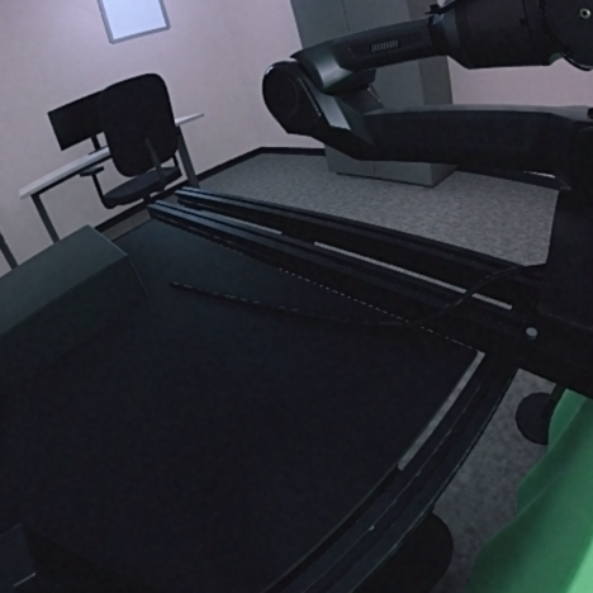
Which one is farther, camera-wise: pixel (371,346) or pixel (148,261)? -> pixel (148,261)
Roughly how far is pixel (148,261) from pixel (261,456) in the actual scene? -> 405 mm
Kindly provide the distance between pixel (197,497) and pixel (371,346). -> 186 mm
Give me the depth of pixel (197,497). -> 219 mm
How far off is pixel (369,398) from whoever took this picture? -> 263 mm
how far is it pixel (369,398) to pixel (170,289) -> 305 mm
